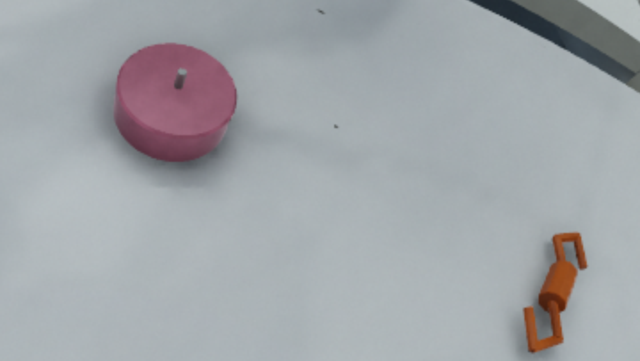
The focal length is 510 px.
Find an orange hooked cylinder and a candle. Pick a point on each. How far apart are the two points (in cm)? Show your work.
Orange hooked cylinder: at (555, 304), depth ~ 16.3 cm
Candle: at (152, 114), depth ~ 13.5 cm
Offset across the image ~ 14.8 cm
Depth offset = 16.3 - 13.5 = 2.8 cm
Straight-line distance = sqrt(offset across the image**2 + depth offset**2) = sqrt(14.8**2 + 2.8**2) = 15.1 cm
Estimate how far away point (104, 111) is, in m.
0.146
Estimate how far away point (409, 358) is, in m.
0.141
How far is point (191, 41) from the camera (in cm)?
17.3
